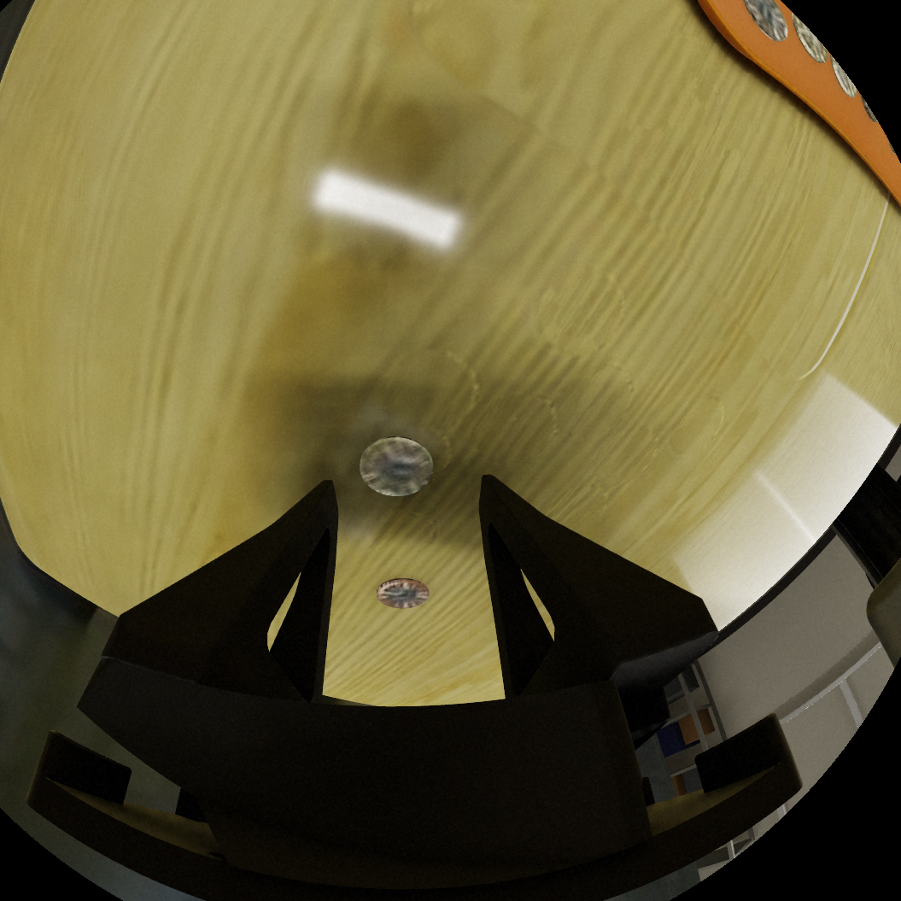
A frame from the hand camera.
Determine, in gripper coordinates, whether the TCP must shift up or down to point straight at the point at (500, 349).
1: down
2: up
2
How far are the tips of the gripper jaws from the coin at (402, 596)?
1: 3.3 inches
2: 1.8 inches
1
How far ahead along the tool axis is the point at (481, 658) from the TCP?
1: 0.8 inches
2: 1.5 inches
1
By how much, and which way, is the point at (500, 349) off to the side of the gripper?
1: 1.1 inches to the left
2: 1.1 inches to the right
2
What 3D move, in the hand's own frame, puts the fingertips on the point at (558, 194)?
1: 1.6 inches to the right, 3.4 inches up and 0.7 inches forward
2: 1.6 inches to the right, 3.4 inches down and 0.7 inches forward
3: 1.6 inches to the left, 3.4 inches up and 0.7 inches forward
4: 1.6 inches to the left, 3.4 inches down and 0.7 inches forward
1
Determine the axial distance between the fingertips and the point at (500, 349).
0.7 inches
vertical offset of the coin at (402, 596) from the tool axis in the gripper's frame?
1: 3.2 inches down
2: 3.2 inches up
1
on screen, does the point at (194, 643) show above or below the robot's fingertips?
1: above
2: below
2
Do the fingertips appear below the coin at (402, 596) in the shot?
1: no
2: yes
1
